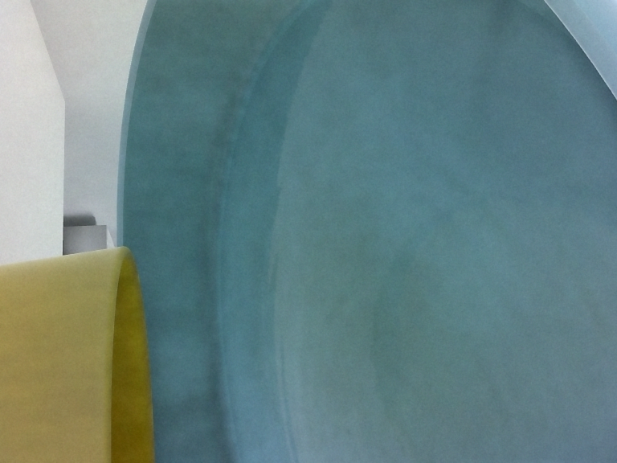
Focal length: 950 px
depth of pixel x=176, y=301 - 22 centimeters
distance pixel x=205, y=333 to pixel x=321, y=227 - 7 centimeters
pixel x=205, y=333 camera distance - 23 centimeters
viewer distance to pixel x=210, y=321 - 23 centimeters
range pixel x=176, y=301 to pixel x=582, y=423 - 13 centimeters
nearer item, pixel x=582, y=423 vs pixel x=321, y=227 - pixel x=582, y=423
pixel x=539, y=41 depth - 11 centimeters
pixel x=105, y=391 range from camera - 12 centimeters
